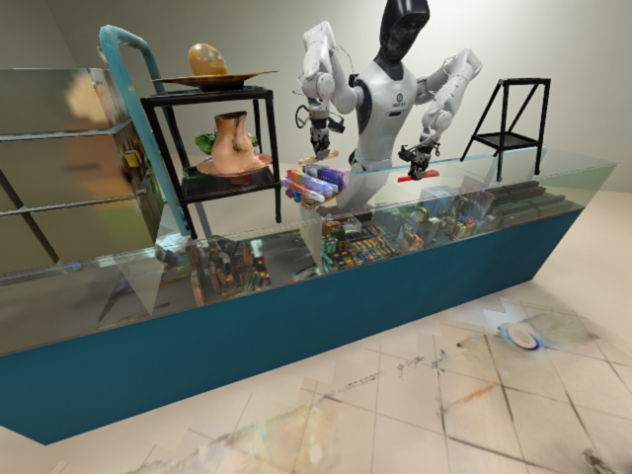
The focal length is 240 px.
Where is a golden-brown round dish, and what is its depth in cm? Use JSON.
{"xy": [215, 80], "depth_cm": 58.5}
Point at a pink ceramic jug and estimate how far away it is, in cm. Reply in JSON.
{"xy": [230, 159], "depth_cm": 71.6}
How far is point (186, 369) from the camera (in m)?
1.072
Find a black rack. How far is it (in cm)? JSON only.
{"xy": [502, 143], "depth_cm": 106.0}
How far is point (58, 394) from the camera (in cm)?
91.0
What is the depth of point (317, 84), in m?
0.765
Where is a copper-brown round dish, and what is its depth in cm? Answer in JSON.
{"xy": [242, 178], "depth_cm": 77.7}
